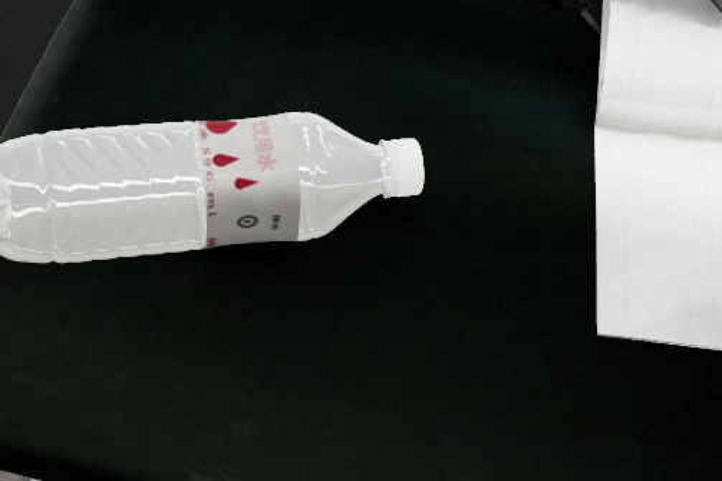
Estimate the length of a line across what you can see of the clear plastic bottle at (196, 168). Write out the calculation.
Physical size ≈ 6.7 cm
Endpoints: (193, 122), (203, 248)
Size in pixels = √((203 - 193)² + (248 - 122)²) = 126 px
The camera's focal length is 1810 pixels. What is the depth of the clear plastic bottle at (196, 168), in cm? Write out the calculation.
Distance from the camera = focal length × physical size / size in pixels = 1810 × 6.7 / 126 = 96.2 cm
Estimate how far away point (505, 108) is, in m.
1.075
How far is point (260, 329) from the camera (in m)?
0.948
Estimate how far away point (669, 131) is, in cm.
106.7
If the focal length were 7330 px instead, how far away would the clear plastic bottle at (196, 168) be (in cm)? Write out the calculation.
Distance from the camera = focal length × physical size / size in pixels = 7330 × 6.7 / 126 = 389.8 cm
